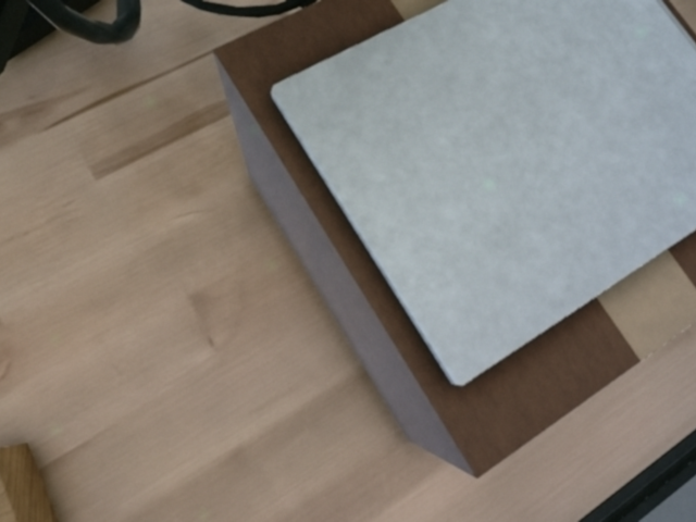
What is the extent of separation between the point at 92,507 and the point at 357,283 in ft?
0.670

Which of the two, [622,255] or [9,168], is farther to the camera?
[9,168]

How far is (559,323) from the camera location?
18.9 cm

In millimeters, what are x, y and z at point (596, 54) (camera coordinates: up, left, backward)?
(82, -99, -207)

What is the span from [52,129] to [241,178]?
11.8cm

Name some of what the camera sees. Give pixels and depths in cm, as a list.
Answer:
- white rectangular panel [598, 158]: 19.6 cm

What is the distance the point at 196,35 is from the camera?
0.347 meters

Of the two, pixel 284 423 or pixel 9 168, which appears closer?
pixel 284 423

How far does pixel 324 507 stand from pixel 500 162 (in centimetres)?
20.6

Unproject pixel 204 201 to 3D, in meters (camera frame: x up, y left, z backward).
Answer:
(0.036, 0.086, -0.321)

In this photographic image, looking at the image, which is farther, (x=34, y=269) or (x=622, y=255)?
(x=34, y=269)

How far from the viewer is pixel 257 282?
1.023ft

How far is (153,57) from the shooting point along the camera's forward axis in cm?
34.1

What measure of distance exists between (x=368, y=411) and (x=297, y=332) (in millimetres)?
61

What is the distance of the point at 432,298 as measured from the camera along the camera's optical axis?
0.179 metres

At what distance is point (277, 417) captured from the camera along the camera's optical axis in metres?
0.295

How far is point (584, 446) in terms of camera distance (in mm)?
303

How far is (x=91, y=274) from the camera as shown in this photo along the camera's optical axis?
306mm
